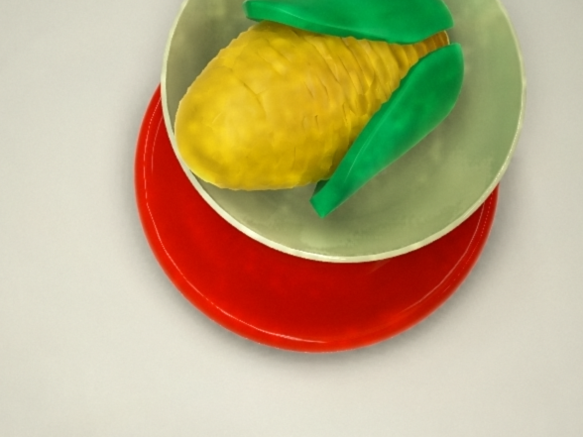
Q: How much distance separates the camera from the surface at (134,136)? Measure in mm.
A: Depth: 237 mm.
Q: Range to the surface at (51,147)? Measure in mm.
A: Maybe 236 mm.
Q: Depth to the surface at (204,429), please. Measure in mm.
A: Depth: 223 mm.
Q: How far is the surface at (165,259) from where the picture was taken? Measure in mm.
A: The camera is 218 mm from the surface at (165,259).
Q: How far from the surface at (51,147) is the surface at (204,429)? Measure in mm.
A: Roughly 86 mm in a straight line.
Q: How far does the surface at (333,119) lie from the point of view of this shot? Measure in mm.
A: Estimated at 181 mm.
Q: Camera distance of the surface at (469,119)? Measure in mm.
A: Estimated at 214 mm.
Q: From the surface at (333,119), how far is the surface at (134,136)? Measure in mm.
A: Roughly 76 mm in a straight line.
